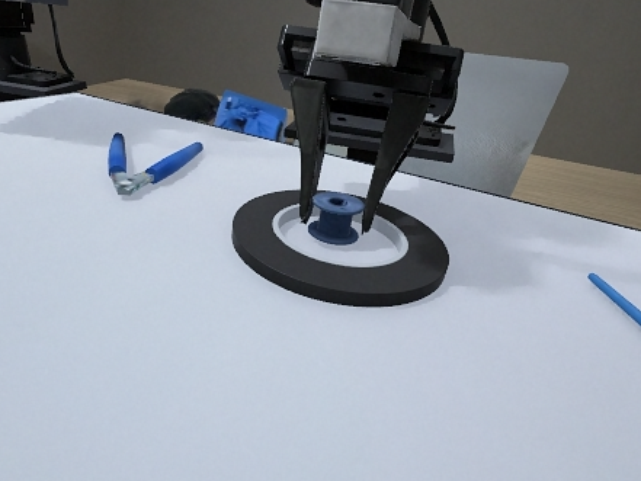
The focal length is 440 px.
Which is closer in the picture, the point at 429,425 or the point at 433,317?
the point at 429,425

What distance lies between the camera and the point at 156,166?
29.0cm

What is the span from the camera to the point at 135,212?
9.94 inches

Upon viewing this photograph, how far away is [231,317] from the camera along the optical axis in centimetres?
18.4

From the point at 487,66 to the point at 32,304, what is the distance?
1.297 meters

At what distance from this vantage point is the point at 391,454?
0.462ft

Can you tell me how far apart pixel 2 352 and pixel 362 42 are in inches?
6.71

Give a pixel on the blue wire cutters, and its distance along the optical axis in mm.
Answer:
(166, 167), 297 mm

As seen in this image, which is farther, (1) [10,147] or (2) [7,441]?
(1) [10,147]

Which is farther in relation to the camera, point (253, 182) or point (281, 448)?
point (253, 182)

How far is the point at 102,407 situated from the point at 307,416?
0.065m

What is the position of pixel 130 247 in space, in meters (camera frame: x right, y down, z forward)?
(-0.097, 0.004, 0.218)

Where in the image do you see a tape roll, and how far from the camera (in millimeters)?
(419, 269), 230 millimeters

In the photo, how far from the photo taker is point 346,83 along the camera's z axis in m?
0.238

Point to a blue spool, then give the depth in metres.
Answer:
[332,211], 0.240 metres

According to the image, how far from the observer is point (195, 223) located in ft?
0.831

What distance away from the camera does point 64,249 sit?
0.681 feet

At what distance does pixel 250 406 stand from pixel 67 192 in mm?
194

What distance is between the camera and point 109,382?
0.144 meters

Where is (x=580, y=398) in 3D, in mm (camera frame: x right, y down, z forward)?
(98, 60, 178)
